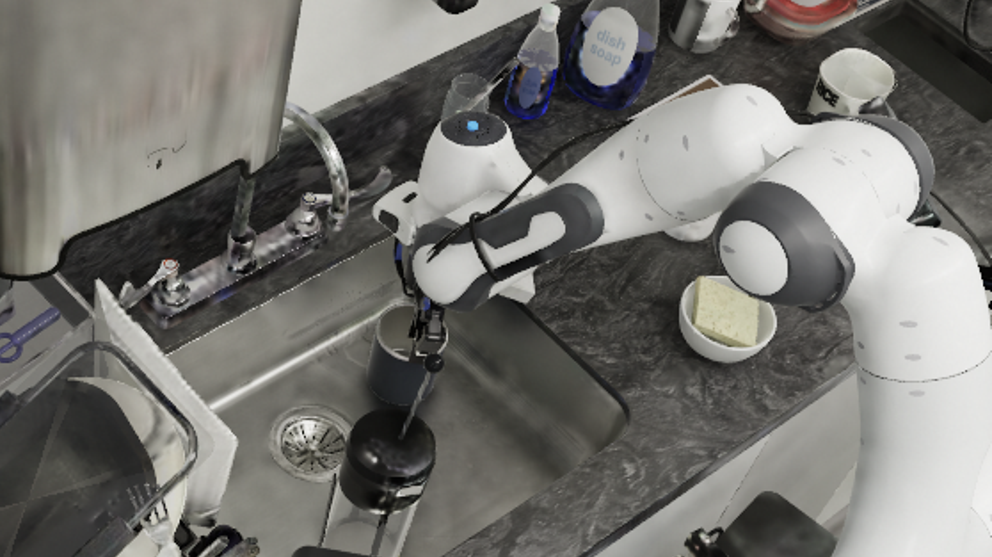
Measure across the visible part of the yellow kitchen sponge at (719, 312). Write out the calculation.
Actual size: about 8.6 cm
Endpoints: (693, 301), (757, 328)
Size in pixels = sqrt((757 - 693)^2 + (328 - 301)^2) = 69 px
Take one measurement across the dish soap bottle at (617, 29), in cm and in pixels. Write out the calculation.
Actual size: about 10.5 cm
Endpoints: (581, 17), (656, 42)
Size in pixels = sqrt((656 - 581)^2 + (42 - 17)^2) = 79 px
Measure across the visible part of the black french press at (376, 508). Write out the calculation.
Actual size: about 10.0 cm
Endpoints: (329, 499), (412, 516)
Size in pixels = sqrt((412 - 329)^2 + (516 - 499)^2) = 85 px
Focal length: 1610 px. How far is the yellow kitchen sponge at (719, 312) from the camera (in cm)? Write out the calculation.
Depth = focal length * actual size / size in pixels = 1610 * 8.6 / 69 = 200.7 cm
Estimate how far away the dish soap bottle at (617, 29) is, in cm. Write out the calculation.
Depth = focal length * actual size / size in pixels = 1610 * 10.5 / 79 = 214.0 cm
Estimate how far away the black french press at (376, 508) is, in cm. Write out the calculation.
Depth = focal length * actual size / size in pixels = 1610 * 10.0 / 85 = 189.4 cm
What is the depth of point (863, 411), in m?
1.399
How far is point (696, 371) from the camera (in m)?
1.942
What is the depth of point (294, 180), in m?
2.015
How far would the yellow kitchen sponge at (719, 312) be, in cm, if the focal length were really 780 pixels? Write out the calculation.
Depth = focal length * actual size / size in pixels = 780 * 8.6 / 69 = 97.2 cm
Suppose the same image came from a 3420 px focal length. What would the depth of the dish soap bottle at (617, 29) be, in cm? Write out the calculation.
Depth = focal length * actual size / size in pixels = 3420 * 10.5 / 79 = 454.6 cm
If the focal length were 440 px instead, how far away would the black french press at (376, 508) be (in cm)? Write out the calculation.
Depth = focal length * actual size / size in pixels = 440 * 10.0 / 85 = 51.8 cm
